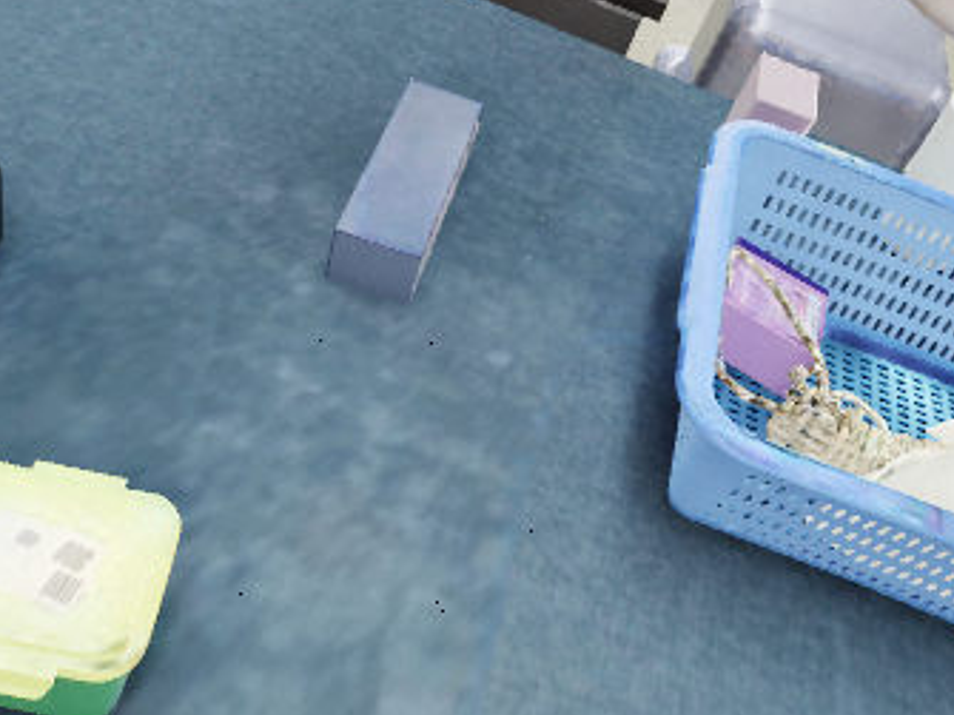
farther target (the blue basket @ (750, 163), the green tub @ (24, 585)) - The blue basket.
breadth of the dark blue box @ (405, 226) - 5.2 cm.
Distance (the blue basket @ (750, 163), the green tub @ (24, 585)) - 47.8 cm.
